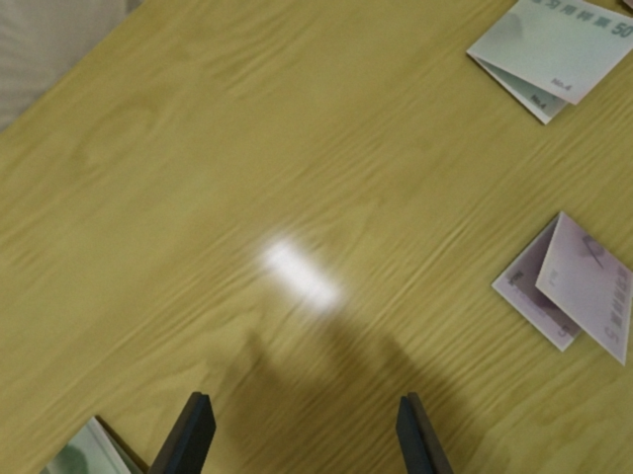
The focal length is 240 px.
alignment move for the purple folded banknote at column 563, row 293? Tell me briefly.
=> 5.4 inches right and 1.2 inches up, roughly.
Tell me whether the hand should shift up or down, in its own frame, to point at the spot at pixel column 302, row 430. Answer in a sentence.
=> Go down.
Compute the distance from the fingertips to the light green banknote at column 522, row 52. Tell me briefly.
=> Roughly 9.5 inches.
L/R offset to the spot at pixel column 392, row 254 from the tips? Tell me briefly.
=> Around 2.1 inches right.
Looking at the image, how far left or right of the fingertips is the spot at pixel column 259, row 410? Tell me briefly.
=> Best guess: 1.2 inches left.
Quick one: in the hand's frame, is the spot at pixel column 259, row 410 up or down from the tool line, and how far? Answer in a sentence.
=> It's 2.1 inches down.
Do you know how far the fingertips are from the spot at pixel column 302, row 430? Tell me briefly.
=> Estimated at 2.8 inches.
